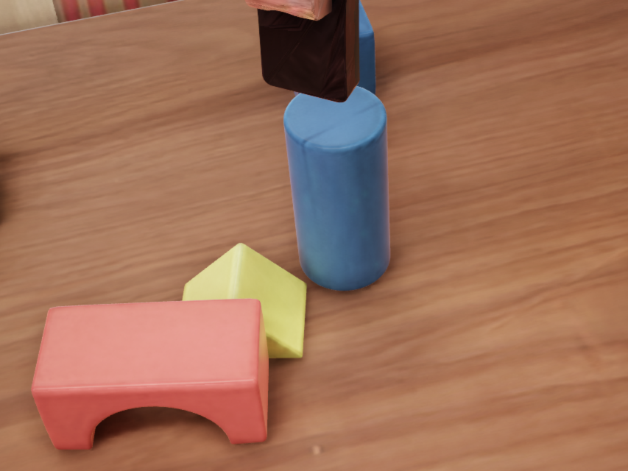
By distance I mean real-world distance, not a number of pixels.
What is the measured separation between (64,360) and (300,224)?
82mm

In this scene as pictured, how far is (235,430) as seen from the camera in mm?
295

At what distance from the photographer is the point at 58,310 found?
300 millimetres

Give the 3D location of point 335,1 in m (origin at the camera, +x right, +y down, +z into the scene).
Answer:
(0.004, -0.048, 0.220)

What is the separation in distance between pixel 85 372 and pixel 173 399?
0.080 ft

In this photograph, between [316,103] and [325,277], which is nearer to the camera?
[316,103]

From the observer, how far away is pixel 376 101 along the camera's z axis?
12.09 inches

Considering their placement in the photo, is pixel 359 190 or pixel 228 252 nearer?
pixel 359 190

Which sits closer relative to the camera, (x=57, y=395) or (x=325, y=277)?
(x=57, y=395)

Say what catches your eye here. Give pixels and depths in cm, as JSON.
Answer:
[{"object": "red-orange arch block", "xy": [147, 364], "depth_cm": 28.5}, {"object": "blue cylinder block", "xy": [333, 163], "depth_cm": 29.8}]

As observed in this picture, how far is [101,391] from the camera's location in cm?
28.2

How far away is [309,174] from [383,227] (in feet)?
0.116

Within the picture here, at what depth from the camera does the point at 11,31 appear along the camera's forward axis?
18.39 inches

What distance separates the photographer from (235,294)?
31.3 cm

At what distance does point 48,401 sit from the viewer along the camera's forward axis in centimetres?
28.5

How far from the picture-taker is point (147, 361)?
0.937 ft

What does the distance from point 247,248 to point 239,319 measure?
0.038 m

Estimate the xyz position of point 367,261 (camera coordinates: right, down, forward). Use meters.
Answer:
(0.017, 0.008, 0.330)
